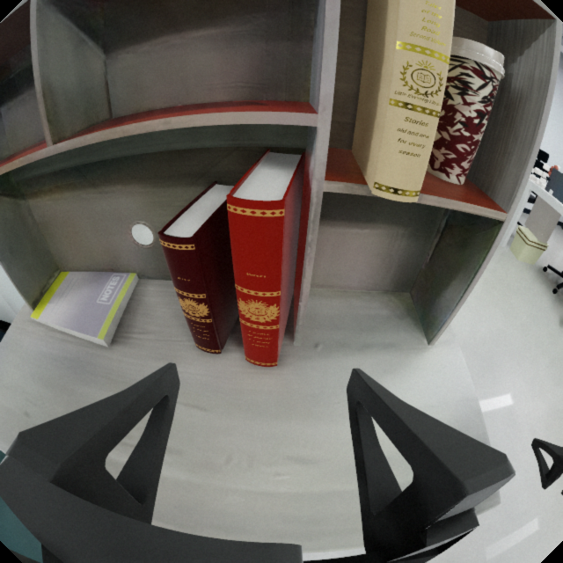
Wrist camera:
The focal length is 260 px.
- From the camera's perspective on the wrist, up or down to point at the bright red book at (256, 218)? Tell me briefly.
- It's up.
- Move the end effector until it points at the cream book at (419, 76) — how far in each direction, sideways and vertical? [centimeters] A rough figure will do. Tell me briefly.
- It needs 11cm to the right and 17cm up.
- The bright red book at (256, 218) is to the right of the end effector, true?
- No
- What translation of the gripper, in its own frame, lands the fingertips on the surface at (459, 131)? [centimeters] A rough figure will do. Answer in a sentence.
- It's 22cm to the right, 15cm up and 20cm forward in the gripper's frame.
